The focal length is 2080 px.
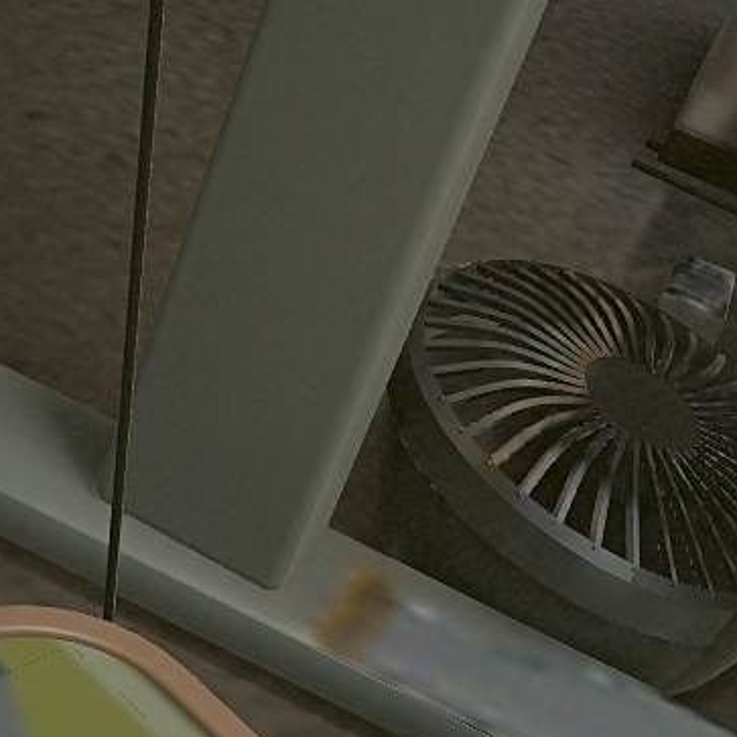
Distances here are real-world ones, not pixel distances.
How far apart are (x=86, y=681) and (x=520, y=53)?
0.246 m

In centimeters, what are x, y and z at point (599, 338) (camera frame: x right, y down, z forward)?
(9.9, -1.3, 88.7)

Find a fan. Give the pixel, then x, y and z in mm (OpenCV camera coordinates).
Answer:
[644,467], at (110, 40, 828)

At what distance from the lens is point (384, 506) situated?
86.3cm

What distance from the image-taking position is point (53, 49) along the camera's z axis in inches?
45.08

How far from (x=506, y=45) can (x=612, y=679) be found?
0.269 meters

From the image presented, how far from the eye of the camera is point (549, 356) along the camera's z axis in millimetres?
859

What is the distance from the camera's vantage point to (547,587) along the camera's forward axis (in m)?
0.801

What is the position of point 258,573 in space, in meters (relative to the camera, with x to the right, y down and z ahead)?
(-0.040, 0.075, 0.769)

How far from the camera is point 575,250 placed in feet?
3.809

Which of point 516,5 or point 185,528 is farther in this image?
point 185,528

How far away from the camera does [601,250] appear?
1.172m

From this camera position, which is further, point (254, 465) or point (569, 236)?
point (569, 236)

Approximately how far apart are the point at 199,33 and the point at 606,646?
0.551 m

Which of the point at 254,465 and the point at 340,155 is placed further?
the point at 254,465

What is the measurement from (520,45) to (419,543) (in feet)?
0.775

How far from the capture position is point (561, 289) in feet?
3.006

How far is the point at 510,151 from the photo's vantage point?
1.240 metres
